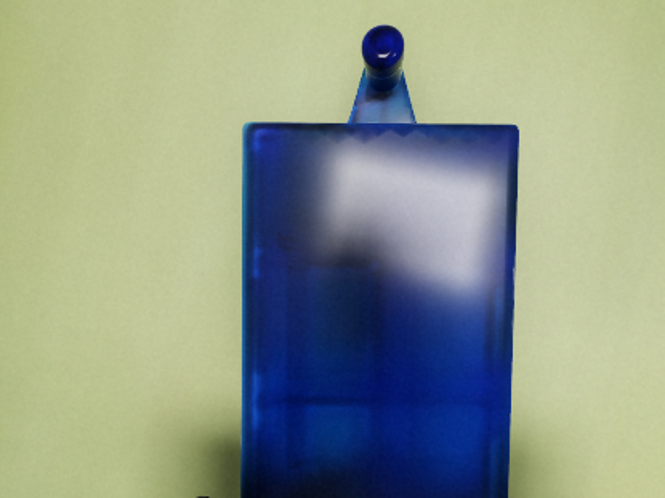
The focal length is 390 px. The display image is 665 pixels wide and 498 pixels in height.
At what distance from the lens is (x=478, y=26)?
0.144 meters

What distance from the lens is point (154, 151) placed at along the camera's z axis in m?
0.160

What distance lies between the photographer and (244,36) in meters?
0.156

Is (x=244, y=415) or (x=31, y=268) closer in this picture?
(x=244, y=415)

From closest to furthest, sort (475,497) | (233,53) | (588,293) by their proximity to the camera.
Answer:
(475,497), (588,293), (233,53)

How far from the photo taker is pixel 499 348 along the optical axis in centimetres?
9.7

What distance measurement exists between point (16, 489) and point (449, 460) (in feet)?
0.558

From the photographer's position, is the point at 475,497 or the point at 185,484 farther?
the point at 185,484

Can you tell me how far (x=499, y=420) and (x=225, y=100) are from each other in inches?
5.70

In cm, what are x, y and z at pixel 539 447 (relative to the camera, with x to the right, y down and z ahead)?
(8.0, 7.7, 13.3)

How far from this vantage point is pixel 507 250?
9.8cm

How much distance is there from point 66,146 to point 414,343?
151 millimetres

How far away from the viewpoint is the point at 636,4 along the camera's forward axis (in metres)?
0.136

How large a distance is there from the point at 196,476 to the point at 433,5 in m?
0.200

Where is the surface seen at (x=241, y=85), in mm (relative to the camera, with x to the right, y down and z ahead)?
(-32, -60, 156)

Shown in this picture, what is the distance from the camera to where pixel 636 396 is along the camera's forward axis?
12.9 cm

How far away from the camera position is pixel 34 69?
16.7cm
